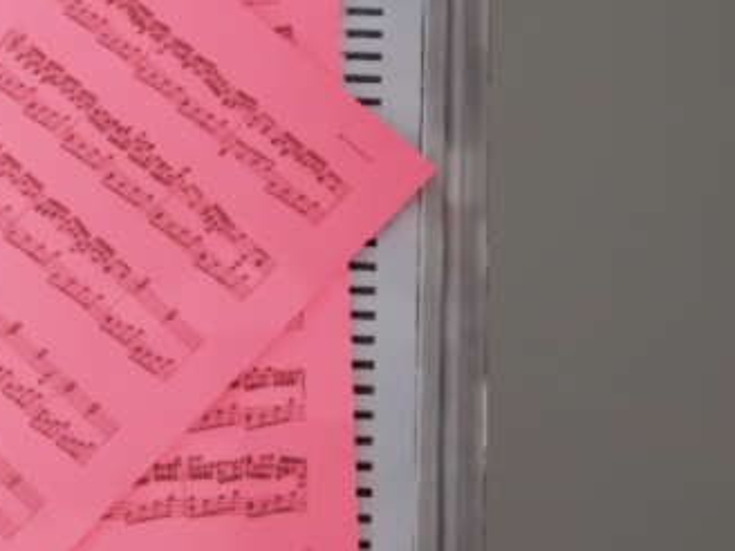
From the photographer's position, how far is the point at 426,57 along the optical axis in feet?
3.281

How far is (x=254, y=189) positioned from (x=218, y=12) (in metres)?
0.088

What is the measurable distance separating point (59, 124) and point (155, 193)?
5.6 cm

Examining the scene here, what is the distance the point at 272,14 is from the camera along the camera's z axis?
1010 millimetres

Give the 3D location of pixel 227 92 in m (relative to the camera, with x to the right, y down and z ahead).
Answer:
(-0.063, -0.082, 0.996)

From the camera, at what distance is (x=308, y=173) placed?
0.983 metres

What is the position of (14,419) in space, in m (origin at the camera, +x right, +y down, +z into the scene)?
(-0.152, 0.062, 0.953)

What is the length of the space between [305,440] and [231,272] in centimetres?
8.2

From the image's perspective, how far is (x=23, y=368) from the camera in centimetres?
96.0

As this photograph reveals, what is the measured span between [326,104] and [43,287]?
15.0 cm

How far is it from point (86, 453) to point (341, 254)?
0.141 metres

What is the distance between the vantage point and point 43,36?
1.006 m

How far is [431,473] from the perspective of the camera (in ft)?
3.104

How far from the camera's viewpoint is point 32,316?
3.172 ft

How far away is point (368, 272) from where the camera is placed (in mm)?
972

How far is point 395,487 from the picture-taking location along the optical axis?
3.096 feet

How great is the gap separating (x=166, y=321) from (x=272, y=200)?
0.234 feet

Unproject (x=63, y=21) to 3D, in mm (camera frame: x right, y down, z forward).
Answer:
(-139, -117, 1008)
